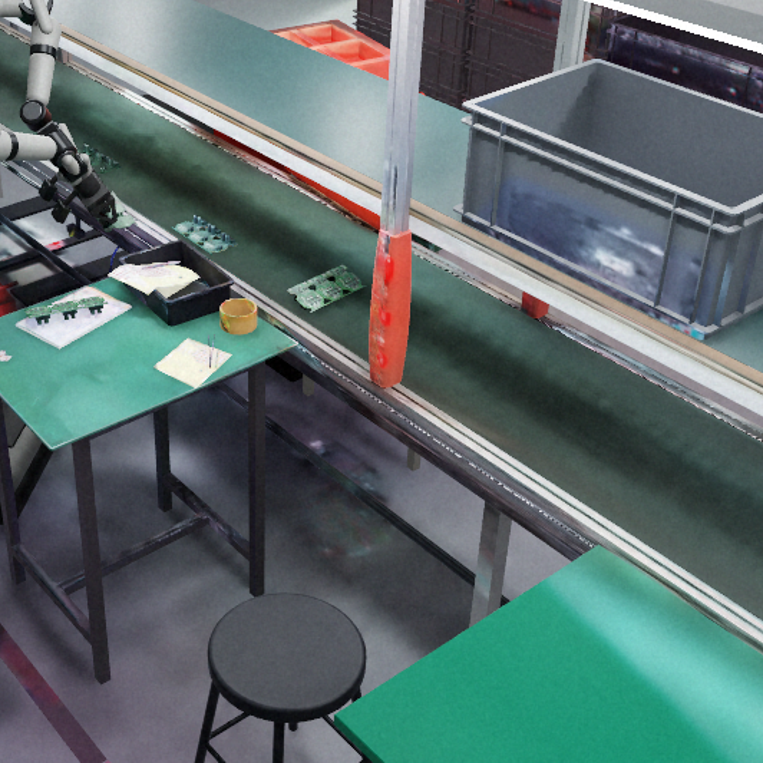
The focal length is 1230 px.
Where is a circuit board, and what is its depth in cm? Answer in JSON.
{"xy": [321, 281], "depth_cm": 282.8}
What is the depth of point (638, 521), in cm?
215.2
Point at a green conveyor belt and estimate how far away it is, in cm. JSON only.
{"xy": [593, 433], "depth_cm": 236.7}
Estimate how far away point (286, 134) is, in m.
2.611
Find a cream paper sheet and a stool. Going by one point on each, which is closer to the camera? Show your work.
Cream paper sheet: at (159, 276), depth ≈ 284.5 cm
Stool: at (296, 653), depth ≈ 230.8 cm
Comparison: 230.8 < 284.5
Answer: stool
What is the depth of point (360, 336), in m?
2.676
